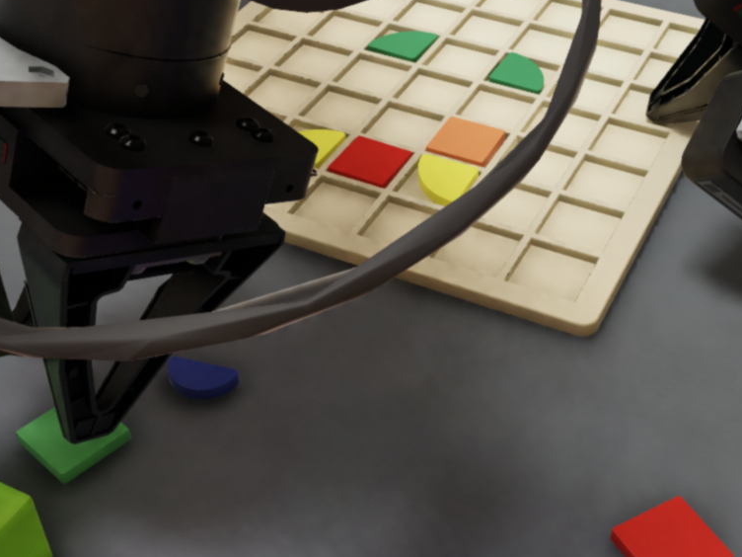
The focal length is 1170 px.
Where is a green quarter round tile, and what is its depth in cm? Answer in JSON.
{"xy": [518, 78], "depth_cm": 51.1}
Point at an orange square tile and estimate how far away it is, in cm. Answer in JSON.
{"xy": [467, 145], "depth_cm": 47.3}
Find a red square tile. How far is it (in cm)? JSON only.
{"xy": [365, 167], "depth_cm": 46.2}
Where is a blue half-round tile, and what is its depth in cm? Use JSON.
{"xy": [197, 375], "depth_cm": 38.1}
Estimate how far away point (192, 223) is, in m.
0.27
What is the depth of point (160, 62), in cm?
27.1
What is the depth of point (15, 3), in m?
0.27
